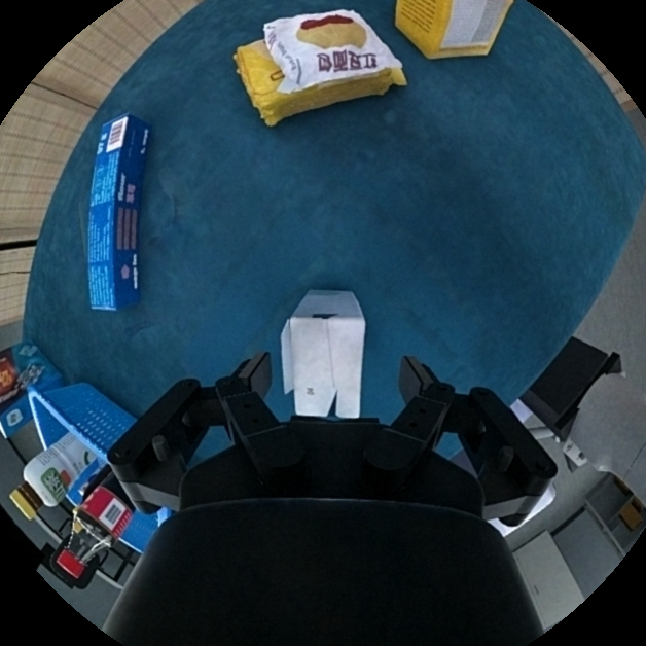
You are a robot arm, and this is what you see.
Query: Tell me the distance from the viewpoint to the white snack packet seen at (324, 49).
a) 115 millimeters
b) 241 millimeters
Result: a
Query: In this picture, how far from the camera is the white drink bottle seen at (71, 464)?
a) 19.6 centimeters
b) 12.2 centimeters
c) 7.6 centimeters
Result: a
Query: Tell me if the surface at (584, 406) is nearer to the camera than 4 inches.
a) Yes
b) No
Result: b
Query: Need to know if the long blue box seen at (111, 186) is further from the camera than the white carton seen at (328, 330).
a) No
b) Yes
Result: b
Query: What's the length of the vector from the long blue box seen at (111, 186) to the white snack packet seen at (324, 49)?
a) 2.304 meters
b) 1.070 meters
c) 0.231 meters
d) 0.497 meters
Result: c
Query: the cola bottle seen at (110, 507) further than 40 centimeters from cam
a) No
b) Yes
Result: a
